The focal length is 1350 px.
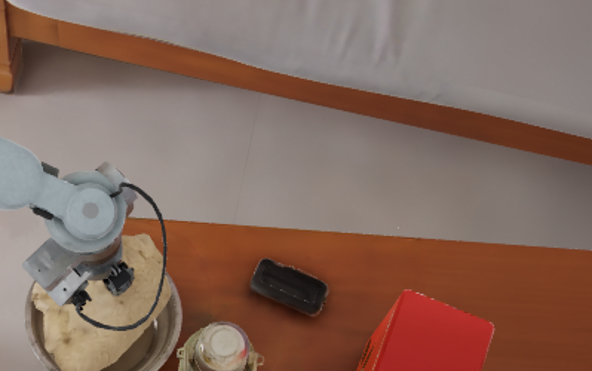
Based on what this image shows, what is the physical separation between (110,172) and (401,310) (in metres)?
0.436

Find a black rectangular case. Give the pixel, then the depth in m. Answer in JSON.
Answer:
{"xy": [285, 291], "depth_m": 1.969}

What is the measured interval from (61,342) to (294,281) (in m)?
0.359

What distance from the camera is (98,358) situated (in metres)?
1.811

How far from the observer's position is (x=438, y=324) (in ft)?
5.676

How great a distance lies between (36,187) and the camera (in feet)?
4.861

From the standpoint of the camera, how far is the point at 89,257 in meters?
1.589

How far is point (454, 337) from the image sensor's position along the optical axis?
5.660ft

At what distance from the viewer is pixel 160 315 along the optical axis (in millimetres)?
1929

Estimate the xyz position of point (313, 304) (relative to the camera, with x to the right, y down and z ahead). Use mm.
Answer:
(26, 174, 1961)

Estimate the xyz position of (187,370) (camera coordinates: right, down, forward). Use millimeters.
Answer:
(-143, 245, 1775)

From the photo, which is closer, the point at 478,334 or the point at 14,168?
the point at 14,168

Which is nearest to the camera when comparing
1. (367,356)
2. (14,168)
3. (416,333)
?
(14,168)

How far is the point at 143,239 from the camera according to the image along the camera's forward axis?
1847mm

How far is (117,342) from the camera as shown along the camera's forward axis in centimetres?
180.7

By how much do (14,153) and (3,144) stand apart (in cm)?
1.5

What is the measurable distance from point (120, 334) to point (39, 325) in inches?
5.58
